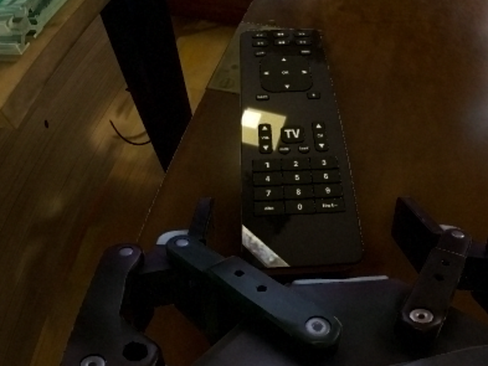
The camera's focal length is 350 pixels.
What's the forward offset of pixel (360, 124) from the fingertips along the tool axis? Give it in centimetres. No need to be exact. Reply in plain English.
Roughly 6 cm ahead of the tips.

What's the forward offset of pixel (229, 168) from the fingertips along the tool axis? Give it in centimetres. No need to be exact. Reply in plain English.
Roughly 4 cm ahead of the tips.

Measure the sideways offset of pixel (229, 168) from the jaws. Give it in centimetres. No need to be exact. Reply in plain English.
4 cm to the left to line up with pixel (229, 168).

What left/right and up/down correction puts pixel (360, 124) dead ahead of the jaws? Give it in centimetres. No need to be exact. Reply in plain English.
Move the gripper 4 cm to the right and 3 cm up.

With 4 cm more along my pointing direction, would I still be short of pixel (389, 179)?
No.

